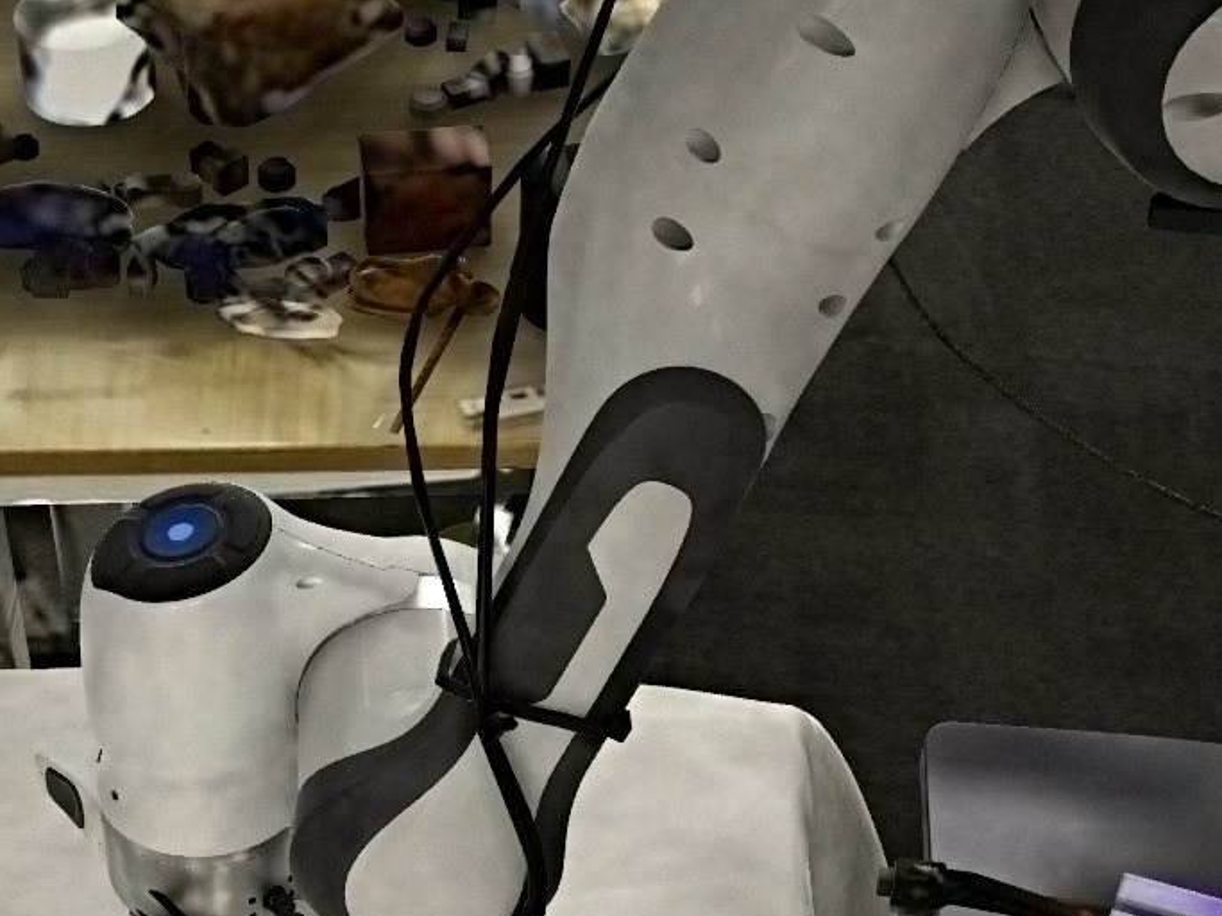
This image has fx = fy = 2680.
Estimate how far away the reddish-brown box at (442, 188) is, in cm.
173.9
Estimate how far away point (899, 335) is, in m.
2.919
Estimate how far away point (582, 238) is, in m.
0.888
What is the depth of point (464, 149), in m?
1.722
